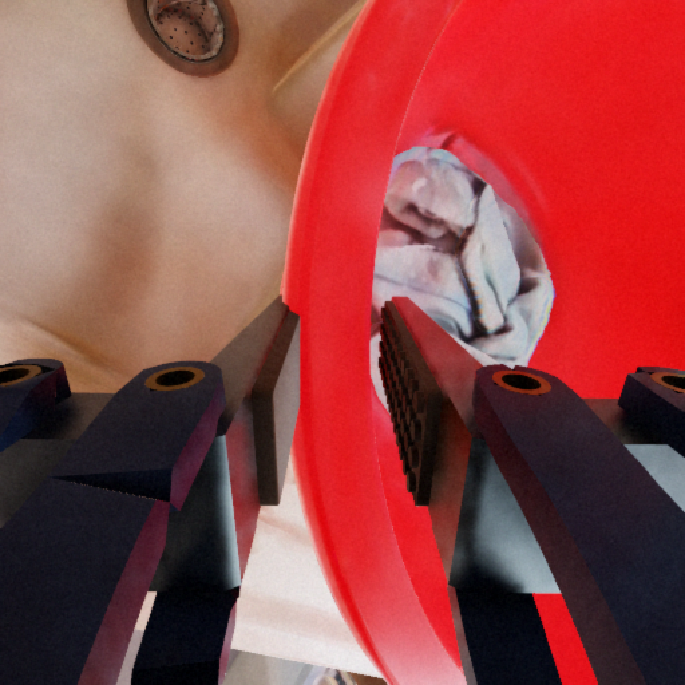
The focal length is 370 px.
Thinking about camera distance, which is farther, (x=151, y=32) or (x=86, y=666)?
(x=151, y=32)

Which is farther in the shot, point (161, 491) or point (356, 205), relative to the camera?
point (356, 205)

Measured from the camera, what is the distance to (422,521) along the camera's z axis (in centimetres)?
25.9

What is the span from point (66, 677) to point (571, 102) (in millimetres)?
320

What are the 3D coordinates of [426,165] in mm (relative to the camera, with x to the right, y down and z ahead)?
(57, -122, 254)

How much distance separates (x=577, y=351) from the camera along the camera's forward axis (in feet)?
1.087

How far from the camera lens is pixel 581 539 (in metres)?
0.022

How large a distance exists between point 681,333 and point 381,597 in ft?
1.036

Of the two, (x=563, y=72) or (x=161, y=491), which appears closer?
(x=161, y=491)

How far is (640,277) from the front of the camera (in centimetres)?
29.4

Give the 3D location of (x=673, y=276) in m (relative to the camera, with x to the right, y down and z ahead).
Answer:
(0.249, -0.050, 0.279)

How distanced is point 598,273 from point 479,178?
5.17 inches

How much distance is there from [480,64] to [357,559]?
0.802 ft

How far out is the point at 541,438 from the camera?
31 millimetres

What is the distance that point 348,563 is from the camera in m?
0.092

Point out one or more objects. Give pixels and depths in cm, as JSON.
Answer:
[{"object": "round perforated drain strainer", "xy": [163, 8], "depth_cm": 42.1}, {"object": "sink drain", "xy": [226, 8], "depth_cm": 41.4}]

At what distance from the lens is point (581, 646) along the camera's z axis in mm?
187

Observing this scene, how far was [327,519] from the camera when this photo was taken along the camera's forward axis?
0.290 ft
